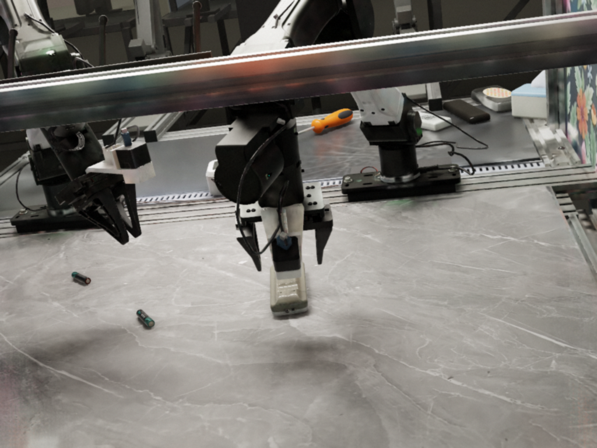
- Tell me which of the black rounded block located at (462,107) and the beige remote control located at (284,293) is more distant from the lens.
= black rounded block
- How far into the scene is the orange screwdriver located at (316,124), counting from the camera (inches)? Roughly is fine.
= 70
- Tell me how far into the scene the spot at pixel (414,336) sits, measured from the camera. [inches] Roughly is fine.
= 38
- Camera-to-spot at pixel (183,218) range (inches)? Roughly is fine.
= 57
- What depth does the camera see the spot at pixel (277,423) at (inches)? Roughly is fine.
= 34
